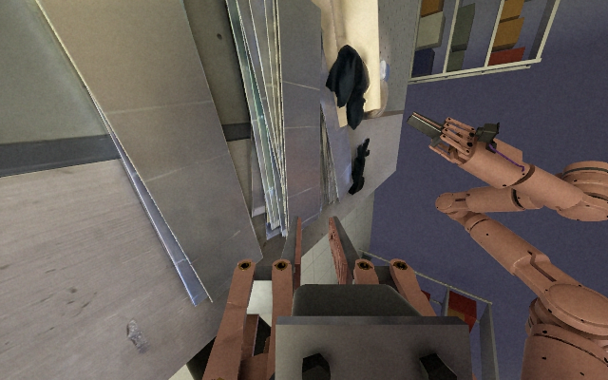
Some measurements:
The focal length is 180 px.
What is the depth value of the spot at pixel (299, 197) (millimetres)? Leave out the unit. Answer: 344
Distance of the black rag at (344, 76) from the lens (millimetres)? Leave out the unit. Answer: 380
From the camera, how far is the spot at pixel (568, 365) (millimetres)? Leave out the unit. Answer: 286
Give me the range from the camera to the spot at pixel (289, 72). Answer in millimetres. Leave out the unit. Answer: 268
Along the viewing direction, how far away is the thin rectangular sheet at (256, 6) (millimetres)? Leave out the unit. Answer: 223
